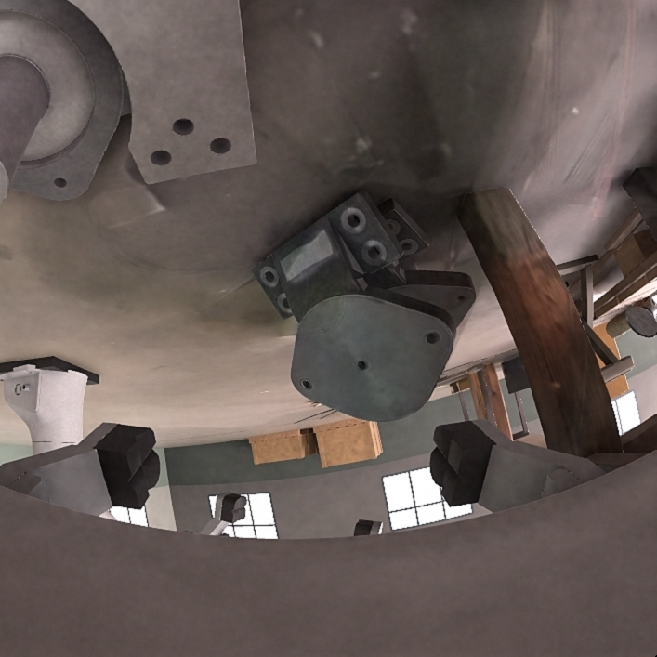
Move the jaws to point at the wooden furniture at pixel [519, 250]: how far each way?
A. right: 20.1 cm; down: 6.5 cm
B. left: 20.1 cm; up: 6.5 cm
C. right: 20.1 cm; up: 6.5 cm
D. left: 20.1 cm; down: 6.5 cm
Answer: C.
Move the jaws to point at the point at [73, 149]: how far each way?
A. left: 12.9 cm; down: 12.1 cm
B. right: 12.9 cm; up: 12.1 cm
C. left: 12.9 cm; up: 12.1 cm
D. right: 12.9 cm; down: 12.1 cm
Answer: C.
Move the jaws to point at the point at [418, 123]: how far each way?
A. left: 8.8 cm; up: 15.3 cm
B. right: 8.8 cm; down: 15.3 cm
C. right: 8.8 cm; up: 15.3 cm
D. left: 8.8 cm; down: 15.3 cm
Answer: C.
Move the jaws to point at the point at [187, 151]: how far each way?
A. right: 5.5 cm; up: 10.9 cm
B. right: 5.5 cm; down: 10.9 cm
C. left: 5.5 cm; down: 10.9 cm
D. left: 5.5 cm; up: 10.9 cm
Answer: D.
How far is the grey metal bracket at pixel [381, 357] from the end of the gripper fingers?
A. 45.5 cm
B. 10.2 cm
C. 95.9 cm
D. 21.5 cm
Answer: D.
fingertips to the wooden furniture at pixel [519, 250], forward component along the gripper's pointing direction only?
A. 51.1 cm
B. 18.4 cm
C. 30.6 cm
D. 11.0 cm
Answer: B.
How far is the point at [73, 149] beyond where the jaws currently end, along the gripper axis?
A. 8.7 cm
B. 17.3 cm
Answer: A.
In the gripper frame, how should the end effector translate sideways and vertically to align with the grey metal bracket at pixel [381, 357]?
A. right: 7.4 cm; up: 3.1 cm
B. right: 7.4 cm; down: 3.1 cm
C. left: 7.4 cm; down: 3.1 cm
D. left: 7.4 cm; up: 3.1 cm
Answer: B.
